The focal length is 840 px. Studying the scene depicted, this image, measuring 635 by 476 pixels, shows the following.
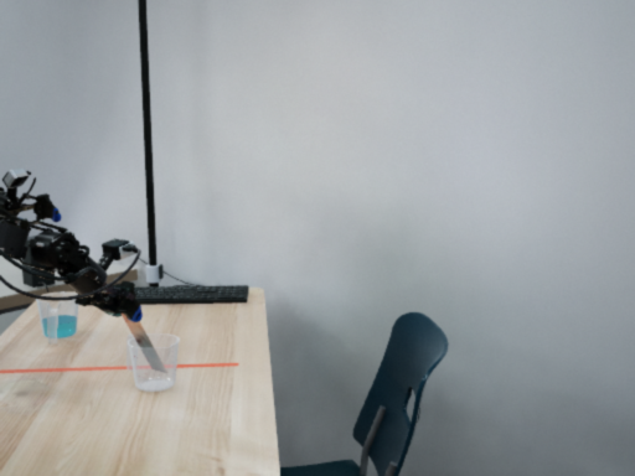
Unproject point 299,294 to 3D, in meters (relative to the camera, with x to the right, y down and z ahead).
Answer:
(-0.049, 0.154, 2.291)

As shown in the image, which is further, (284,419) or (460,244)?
(284,419)

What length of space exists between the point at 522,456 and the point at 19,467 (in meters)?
1.171

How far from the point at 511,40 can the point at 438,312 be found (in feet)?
2.157

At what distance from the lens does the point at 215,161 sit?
2419 mm

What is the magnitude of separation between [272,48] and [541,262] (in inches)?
35.93

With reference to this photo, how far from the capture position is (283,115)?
2.237m

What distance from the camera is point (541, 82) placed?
178.4 cm

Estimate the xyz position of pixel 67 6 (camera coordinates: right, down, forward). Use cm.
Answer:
(-81.6, -75.5, 273.6)

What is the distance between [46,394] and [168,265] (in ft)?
3.654

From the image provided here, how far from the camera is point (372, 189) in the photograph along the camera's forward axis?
2092 mm

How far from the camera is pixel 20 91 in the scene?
2.966 metres

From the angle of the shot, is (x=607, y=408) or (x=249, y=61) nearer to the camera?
(x=607, y=408)

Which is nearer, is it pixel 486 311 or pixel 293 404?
pixel 486 311

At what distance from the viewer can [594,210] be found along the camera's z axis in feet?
5.747

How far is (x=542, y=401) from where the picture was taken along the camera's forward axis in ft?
6.191

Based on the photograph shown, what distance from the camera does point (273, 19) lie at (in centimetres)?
221.1
